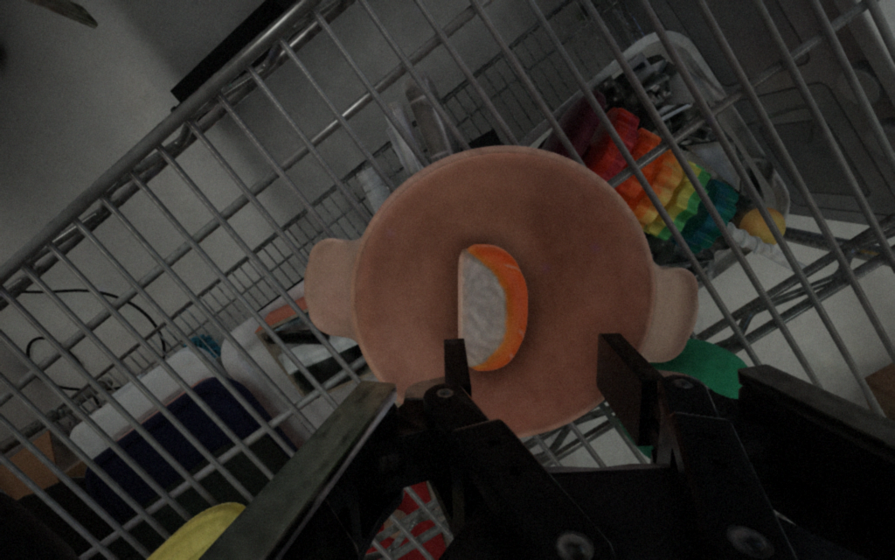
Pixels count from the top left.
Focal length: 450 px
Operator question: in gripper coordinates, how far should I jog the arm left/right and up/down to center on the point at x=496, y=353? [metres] left by 0.008, down by 0.014
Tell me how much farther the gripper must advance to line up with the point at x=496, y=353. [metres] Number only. 0.036
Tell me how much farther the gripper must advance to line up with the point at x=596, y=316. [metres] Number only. 0.045
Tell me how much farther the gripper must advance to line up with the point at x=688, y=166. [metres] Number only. 0.066
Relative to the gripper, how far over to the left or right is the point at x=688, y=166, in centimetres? right by 8.6
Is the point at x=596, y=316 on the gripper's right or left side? right
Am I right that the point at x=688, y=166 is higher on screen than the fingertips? yes
